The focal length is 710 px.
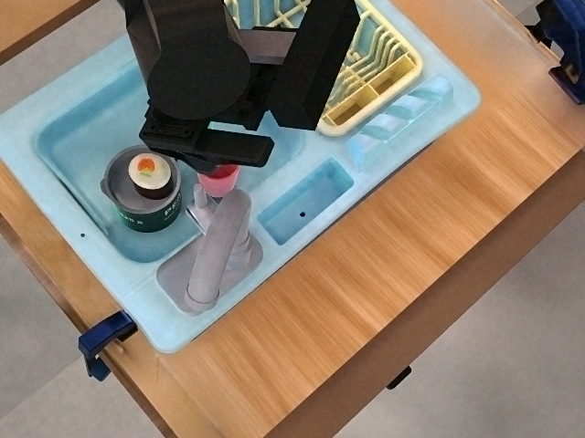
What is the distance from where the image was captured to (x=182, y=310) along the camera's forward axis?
0.579 metres

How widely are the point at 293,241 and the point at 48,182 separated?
0.220 m

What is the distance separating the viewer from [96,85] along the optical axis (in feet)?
2.151

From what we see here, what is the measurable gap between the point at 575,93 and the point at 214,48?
56.0 cm

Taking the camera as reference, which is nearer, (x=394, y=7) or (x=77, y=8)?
(x=394, y=7)

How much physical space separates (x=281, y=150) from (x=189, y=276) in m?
0.182

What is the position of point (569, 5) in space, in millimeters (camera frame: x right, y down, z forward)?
(295, -229, 754)

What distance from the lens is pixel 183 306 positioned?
580 mm

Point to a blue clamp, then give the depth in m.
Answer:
[95,343], 0.611 m

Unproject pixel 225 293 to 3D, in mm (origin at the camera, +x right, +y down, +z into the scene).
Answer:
(-56, 62, 593)

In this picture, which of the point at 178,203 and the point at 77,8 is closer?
the point at 178,203

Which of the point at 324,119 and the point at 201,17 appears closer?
the point at 201,17

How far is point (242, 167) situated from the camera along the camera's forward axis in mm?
700

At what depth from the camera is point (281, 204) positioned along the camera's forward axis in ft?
2.148

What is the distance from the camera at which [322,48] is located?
1.406 feet

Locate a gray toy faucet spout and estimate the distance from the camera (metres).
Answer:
(230, 214), 0.452 metres

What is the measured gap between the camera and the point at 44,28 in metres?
0.807

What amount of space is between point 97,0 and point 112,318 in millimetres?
413

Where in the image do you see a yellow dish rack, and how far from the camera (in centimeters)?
[373, 98], 68.2 centimeters

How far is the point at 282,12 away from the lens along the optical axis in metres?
0.768
